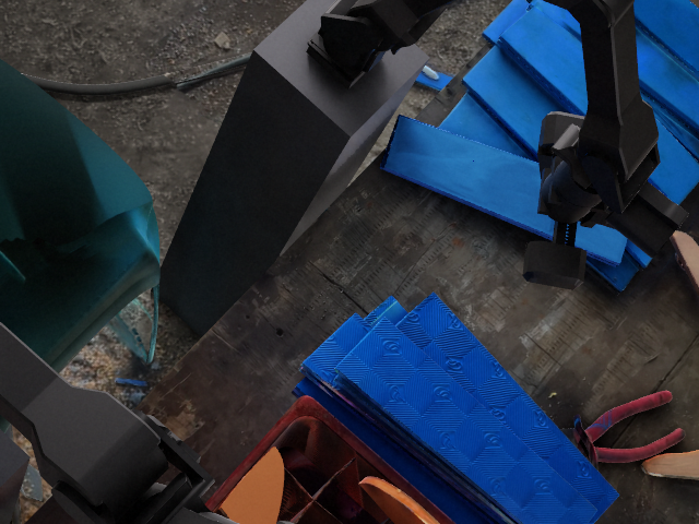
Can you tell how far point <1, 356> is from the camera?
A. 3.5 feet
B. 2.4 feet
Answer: A. 3.5 feet
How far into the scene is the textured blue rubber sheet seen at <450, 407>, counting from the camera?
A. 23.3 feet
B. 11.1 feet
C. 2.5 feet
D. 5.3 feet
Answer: D. 5.3 feet
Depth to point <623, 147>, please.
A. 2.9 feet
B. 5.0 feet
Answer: B. 5.0 feet
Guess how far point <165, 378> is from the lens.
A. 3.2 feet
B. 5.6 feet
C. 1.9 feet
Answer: B. 5.6 feet
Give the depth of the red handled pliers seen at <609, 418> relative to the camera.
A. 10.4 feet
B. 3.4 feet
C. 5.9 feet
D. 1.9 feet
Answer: C. 5.9 feet
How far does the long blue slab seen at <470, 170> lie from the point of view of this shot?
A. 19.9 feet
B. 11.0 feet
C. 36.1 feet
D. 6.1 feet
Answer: D. 6.1 feet
